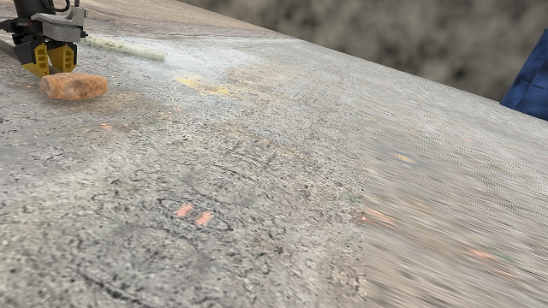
the surface at <84, 32> distance from lens (cm): 52.7
the surface at <69, 26> camera depth (cm): 50.1
camera range to the surface at <91, 95> (cm): 55.0
more distant: the pale speckled pipe at pixel <142, 50> or the surface at <35, 21>: pale speckled pipe at pixel <142, 50>
